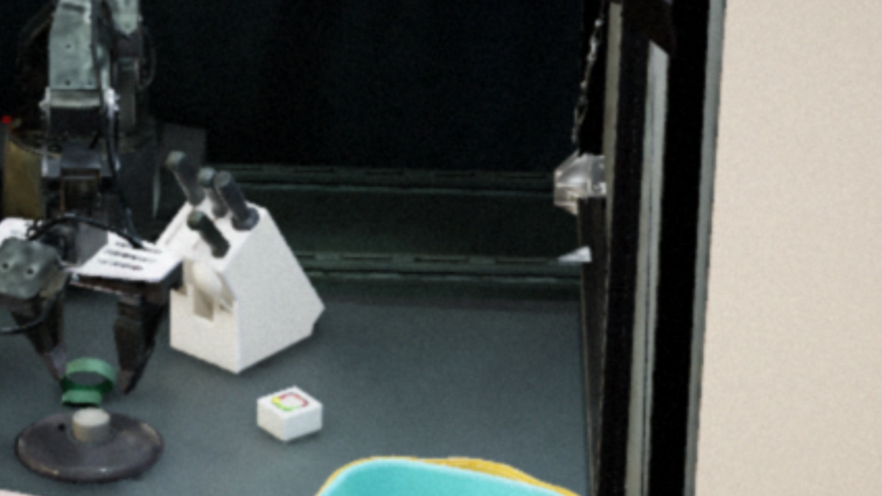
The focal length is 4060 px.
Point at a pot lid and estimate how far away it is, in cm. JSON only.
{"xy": [52, 457], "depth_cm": 306.4}
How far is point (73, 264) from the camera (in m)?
2.98
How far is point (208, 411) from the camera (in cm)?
315.4
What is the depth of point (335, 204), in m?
3.50
